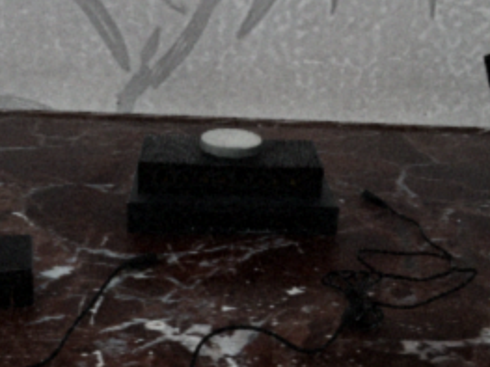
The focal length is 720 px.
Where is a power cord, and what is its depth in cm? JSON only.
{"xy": [362, 308], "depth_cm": 44.1}
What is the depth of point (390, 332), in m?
0.445
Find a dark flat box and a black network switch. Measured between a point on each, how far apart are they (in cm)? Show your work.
Dark flat box: at (272, 213), depth ≈ 54.8 cm
Black network switch: at (174, 168), depth ≈ 54.0 cm
Offset in the image plane ≈ 8.1 cm
Depth offset = 54.8 - 54.0 = 0.8 cm
Total distance = √(offset in the image plane² + depth offset²) = √(8.1² + 0.8²) = 8.1 cm
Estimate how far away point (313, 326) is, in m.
0.443
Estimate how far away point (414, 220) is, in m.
0.598
